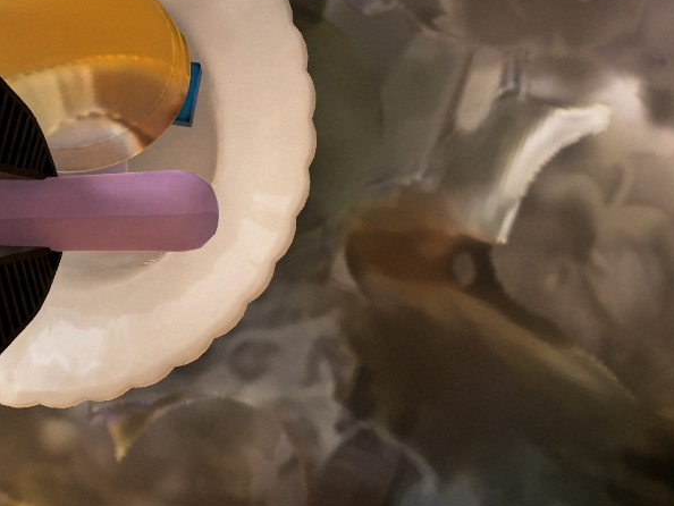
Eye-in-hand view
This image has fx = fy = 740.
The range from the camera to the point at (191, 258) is two hundred twelve millimetres.
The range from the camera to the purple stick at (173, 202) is one hundred sixty-two millimetres.
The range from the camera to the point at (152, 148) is two hundred forty-seven millimetres.
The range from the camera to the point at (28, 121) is one hundred sixty-two millimetres.
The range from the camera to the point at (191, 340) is two hundred millimetres.
